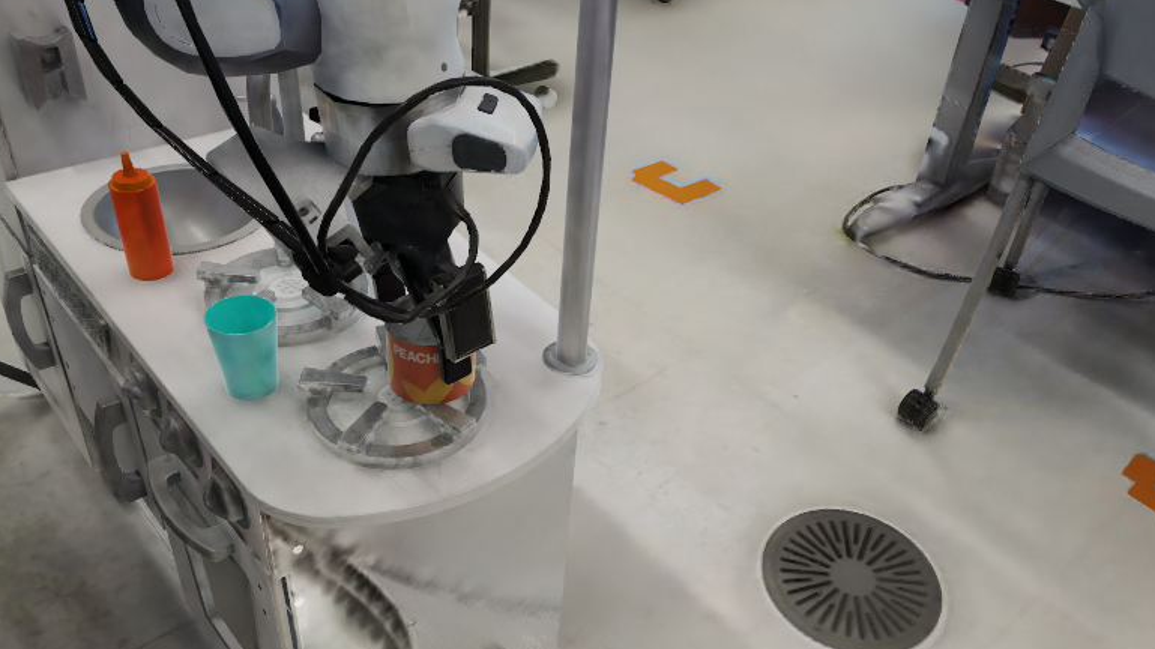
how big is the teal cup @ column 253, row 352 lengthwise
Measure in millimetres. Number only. 78
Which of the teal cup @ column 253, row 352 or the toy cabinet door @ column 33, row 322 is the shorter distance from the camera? teal cup
